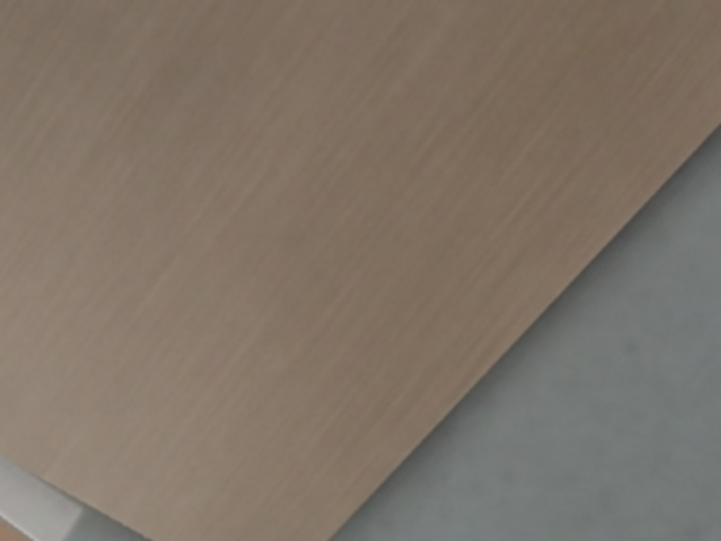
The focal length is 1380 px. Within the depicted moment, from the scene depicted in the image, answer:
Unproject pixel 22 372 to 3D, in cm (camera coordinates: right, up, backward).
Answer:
(-5.4, -1.6, -22.8)

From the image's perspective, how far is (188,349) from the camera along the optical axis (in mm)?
225

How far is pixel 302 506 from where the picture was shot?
0.775ft

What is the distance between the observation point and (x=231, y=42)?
20.5cm

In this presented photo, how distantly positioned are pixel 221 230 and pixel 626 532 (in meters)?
0.099

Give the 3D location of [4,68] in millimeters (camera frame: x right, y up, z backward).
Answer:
(-52, 30, -208)

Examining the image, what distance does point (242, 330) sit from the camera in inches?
8.81

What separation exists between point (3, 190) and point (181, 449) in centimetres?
5.1

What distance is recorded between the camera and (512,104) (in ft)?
0.681

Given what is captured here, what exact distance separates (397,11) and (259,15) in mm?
20

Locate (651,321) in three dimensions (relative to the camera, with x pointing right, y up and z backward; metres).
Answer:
(0.051, -0.009, -0.239)

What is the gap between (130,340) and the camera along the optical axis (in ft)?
0.738

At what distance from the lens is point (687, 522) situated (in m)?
0.256

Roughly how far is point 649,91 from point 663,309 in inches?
1.88

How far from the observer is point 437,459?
25.2 cm

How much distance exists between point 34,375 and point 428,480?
0.072 metres

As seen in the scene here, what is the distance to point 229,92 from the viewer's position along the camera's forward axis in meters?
0.208
